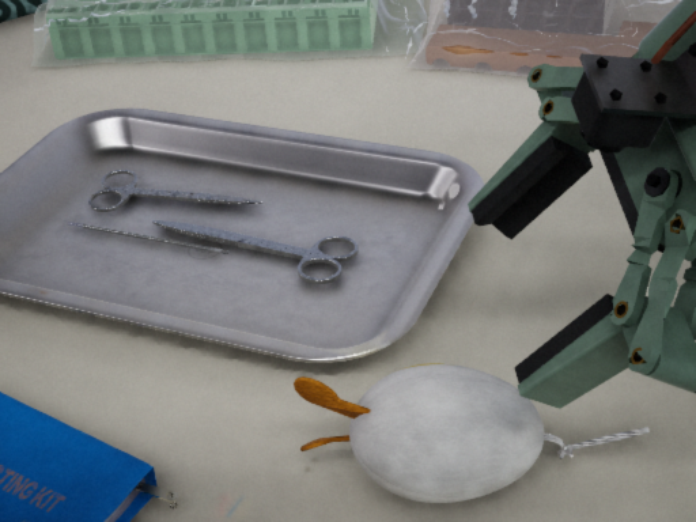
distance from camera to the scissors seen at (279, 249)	26.9 inches
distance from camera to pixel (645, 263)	15.2 inches
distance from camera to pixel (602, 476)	20.7 inches
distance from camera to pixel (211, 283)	26.3 inches
